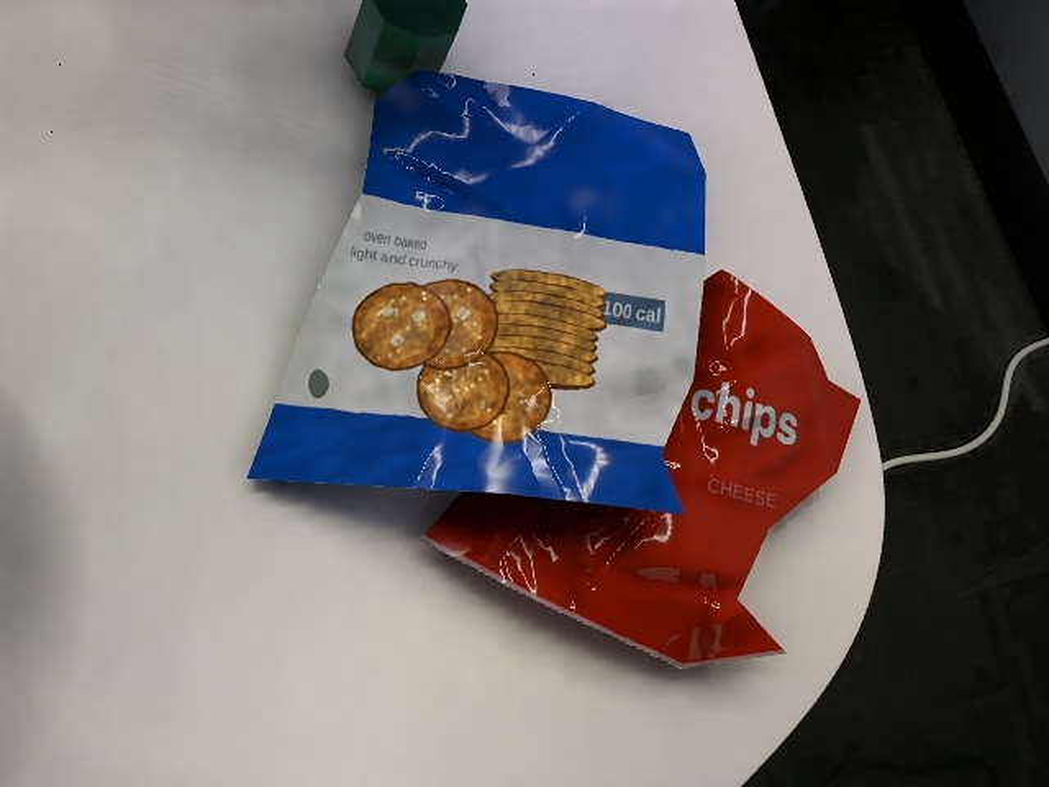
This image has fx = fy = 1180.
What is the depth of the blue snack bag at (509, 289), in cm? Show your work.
True size ~ 13.2 cm
Endpoints: (324, 273), (701, 307)
Size in the image = sqrt((701 - 324)**2 + (307 - 273)**2) = 379 px
Depth = focal length * true size / size in the image = 1180 * 13.2 / 379 = 41.1 cm
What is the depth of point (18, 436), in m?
0.366
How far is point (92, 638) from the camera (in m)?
0.350
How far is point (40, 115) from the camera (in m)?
0.412
